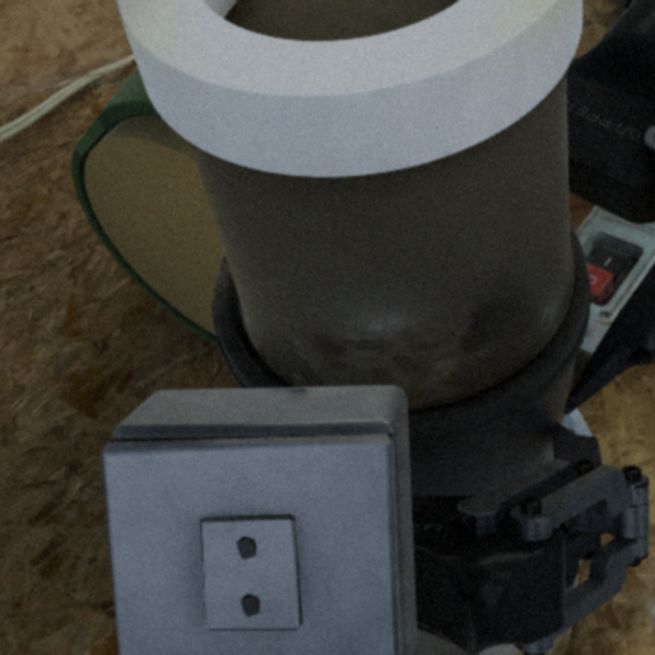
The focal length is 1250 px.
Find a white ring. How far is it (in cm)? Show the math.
Location: (419, 72)
Edges: (145, 88), (553, 88)
Size in pixels = 553 - 145 = 408 px
Actual size ≈ 9.6 cm
Distance from the camera = focal length × actual size / size in pixels = 1250 × 9.6 / 408 = 29.4 cm
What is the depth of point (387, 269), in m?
0.317
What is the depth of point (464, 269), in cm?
32.4
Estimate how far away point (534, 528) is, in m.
0.299
